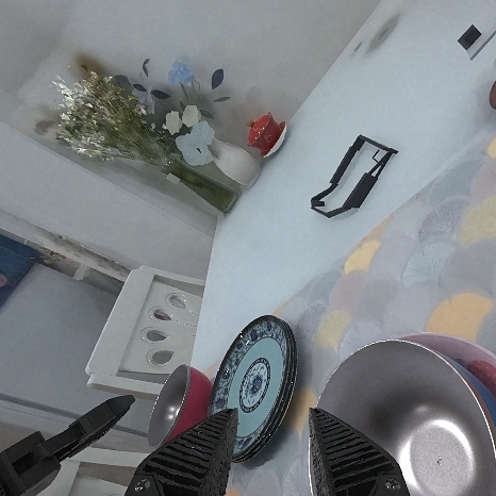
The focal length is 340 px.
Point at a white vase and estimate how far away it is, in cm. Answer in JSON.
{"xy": [245, 169], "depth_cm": 99.3}
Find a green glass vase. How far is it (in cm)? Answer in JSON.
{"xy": [220, 196], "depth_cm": 102.0}
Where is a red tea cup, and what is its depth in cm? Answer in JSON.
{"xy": [273, 134], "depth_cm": 92.3}
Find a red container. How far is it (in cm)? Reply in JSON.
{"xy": [264, 118], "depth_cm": 91.6}
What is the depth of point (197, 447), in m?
0.130
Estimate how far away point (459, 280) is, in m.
0.295
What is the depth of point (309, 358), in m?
0.409
